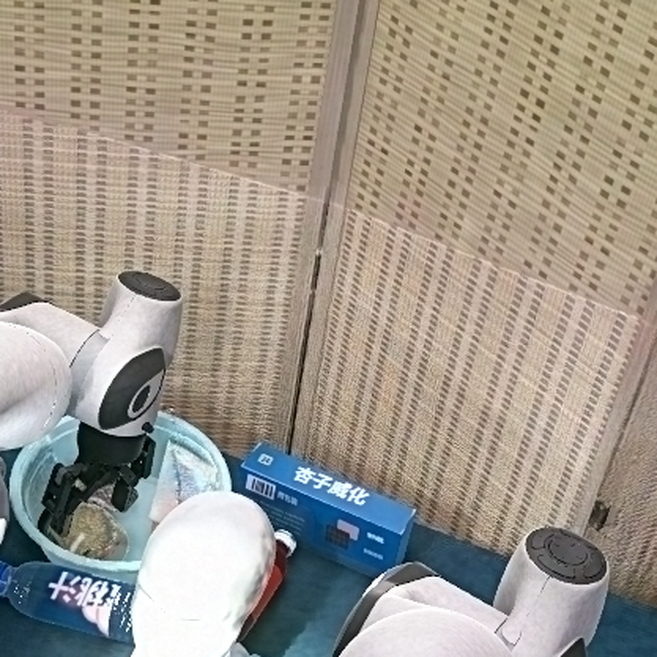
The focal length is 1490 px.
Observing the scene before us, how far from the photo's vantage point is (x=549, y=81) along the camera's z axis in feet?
5.328

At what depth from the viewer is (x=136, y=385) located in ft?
4.936

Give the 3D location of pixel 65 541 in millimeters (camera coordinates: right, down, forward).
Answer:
(-307, 249, 1731)

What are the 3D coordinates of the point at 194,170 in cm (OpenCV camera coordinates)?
(-16.9, -19.8, 188.9)

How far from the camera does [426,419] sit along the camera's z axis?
2.002m

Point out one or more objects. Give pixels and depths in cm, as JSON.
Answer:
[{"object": "blue bottle", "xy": [30, 583], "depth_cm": 168.0}]

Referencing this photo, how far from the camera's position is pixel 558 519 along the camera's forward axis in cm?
188.8

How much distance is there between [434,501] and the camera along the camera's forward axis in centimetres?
206.1

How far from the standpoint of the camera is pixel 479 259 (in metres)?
1.808

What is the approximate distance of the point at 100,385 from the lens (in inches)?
58.60

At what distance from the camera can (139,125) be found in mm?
1839

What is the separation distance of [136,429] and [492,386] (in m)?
0.489
